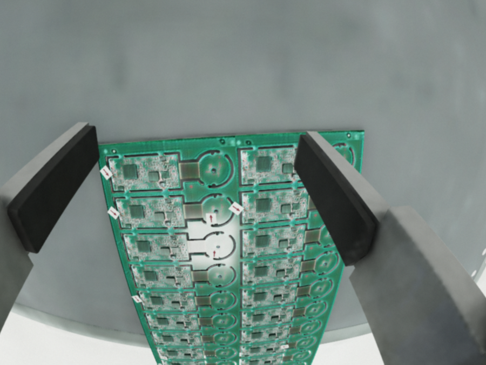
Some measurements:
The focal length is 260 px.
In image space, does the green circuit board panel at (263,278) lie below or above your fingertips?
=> below
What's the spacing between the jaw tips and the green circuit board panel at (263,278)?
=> about 9.8 cm
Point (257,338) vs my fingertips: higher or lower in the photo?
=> lower
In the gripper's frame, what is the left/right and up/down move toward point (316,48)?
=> right 5.5 cm, up 3.0 cm
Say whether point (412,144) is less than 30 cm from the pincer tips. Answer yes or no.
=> yes
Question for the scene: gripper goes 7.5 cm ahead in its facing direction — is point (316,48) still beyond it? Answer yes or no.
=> no
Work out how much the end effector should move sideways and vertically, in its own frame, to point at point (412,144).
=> right 12.3 cm, down 1.3 cm
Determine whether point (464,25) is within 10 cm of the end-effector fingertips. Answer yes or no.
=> no
